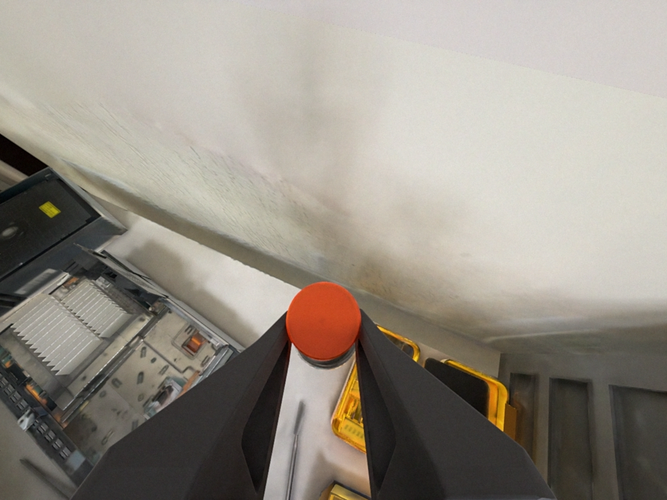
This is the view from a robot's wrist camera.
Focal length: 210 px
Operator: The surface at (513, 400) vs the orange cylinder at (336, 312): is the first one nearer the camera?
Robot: No.
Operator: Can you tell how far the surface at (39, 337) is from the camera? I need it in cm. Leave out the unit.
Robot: 24.9
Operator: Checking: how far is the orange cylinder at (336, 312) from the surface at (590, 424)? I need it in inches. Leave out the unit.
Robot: 11.0
